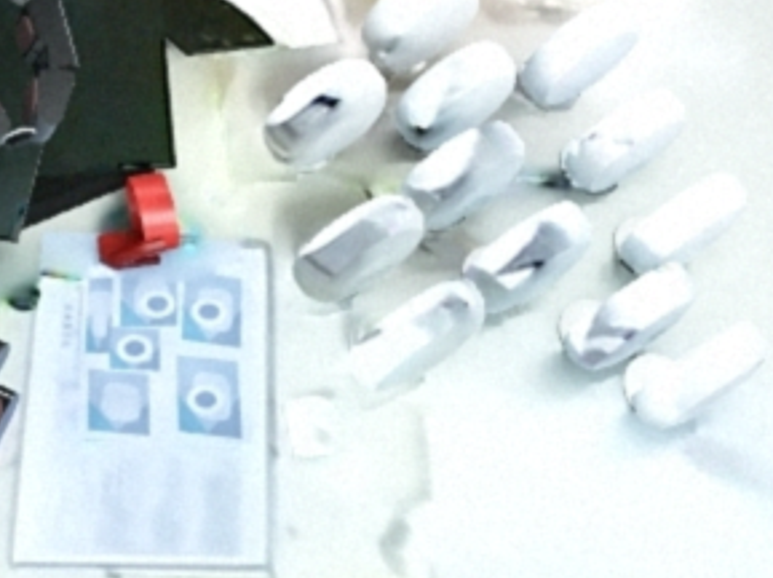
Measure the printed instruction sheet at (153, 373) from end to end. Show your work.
Real size ≈ 27.7 cm
Edge pixels: (144, 574), (158, 265)
Size in pixels = √((158 − 144)² + (574 − 265)²) = 309 px
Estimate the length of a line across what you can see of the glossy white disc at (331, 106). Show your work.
Real size ≈ 13.0 cm
Edge pixels: (273, 160), (373, 69)
Size in pixels = √((373 − 273)² + (160 − 69)²) = 135 px
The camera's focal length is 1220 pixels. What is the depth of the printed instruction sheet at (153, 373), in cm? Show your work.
Distance = focal length × real size / size in pixels = 1220 × 27.7 / 309 = 109.4 cm
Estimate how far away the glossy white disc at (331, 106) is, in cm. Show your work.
Distance = focal length × real size / size in pixels = 1220 × 13.0 / 135 = 117.5 cm
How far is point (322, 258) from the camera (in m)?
1.056
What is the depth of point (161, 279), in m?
1.131
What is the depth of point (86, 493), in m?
1.016
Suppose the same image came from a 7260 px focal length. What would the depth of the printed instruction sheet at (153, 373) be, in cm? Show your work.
Distance = focal length × real size / size in pixels = 7260 × 27.7 / 309 = 650.8 cm
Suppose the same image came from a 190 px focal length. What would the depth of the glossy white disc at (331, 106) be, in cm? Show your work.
Distance = focal length × real size / size in pixels = 190 × 13.0 / 135 = 18.3 cm
